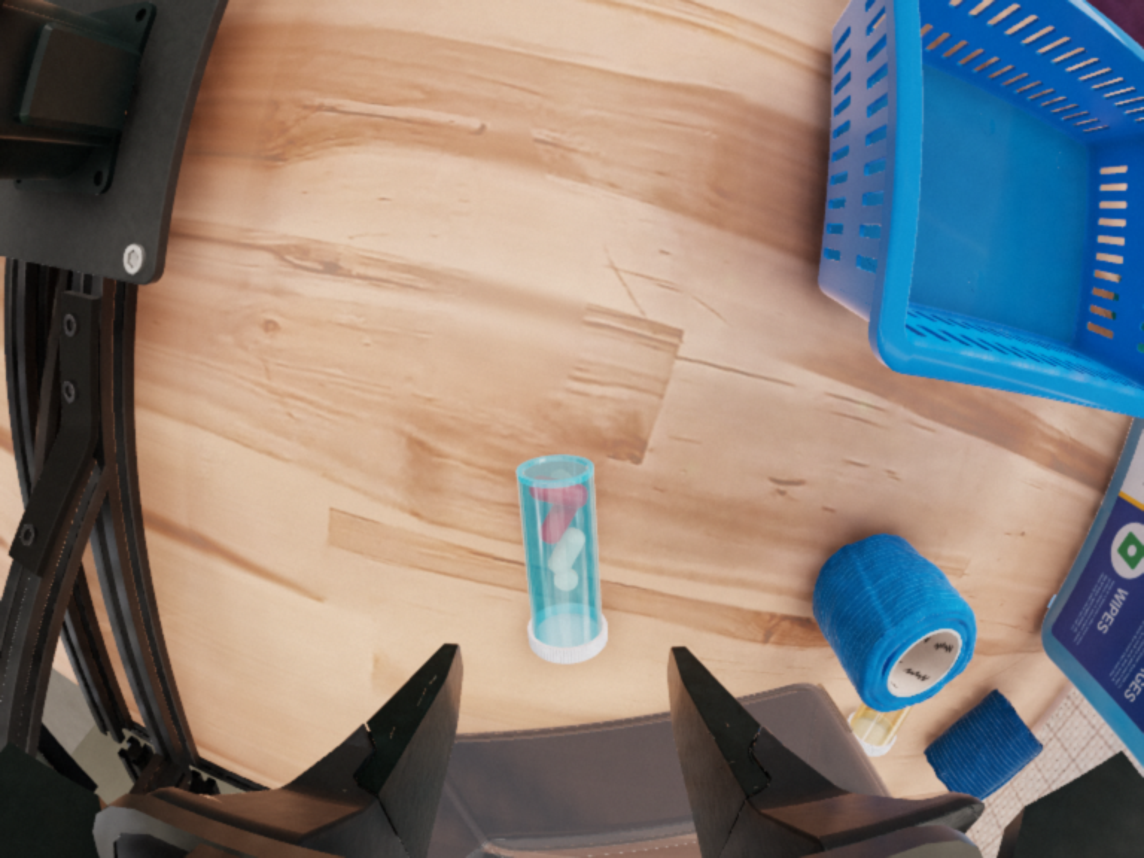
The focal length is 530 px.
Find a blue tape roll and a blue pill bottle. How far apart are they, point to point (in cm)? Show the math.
Blue tape roll: at (927, 632), depth ≈ 12.8 cm
Blue pill bottle: at (563, 534), depth ≈ 14.7 cm
Gap in the image plane ≈ 11.4 cm
Depth gap = 14.7 - 12.8 = 1.9 cm
Straight-line distance = sqrt(gap in the image plane^2 + depth gap^2) = sqrt(11.4^2 + 1.9^2) = 11.6 cm
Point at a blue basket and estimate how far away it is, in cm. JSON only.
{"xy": [997, 256], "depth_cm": 13.7}
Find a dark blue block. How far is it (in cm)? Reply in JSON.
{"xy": [970, 755], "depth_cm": 18.1}
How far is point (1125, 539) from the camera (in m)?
0.147
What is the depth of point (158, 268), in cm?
12.2
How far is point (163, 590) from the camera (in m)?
0.188
